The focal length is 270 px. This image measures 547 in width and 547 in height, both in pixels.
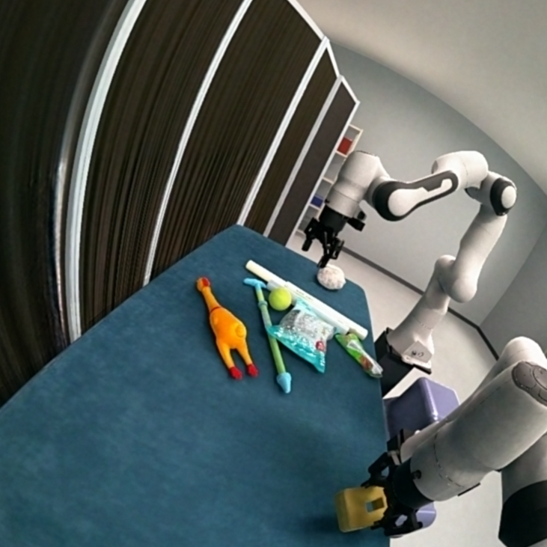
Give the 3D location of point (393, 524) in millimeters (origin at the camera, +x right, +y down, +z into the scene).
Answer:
(178, 364, 245)

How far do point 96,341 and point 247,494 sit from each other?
0.40 metres

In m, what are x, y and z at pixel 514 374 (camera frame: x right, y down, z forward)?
(0.219, 0.090, 0.164)

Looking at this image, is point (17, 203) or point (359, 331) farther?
point (359, 331)

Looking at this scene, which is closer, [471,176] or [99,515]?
[99,515]

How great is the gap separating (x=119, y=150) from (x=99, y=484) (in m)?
0.57

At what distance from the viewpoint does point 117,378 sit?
412mm

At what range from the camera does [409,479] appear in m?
0.23

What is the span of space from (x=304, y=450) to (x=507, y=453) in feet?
1.28

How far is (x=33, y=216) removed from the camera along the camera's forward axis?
306mm

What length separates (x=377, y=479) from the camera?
30.2cm

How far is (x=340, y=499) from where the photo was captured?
30.6cm

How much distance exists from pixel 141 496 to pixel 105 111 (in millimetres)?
590

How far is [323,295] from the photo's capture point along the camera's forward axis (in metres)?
1.03

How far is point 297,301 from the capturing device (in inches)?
32.40

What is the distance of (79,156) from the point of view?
29.9 cm

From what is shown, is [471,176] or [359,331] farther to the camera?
[359,331]
